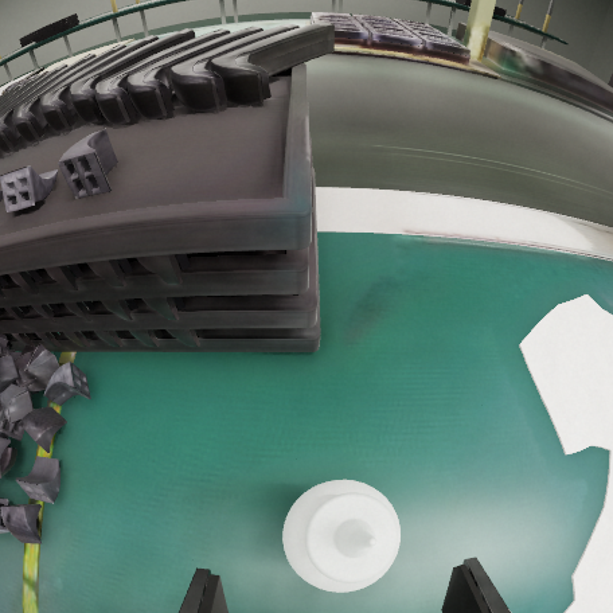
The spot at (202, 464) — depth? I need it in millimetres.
162 mm.
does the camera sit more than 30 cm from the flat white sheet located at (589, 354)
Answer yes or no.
No.
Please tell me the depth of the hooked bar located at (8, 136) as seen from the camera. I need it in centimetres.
That's 15.9 cm.
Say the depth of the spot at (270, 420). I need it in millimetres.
177 mm, roughly.
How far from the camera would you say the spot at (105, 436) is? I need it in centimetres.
The spot at (105, 436) sits about 16.8 cm away.
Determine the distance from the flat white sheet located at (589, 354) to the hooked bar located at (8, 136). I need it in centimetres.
About 41.9 cm, straight-line.
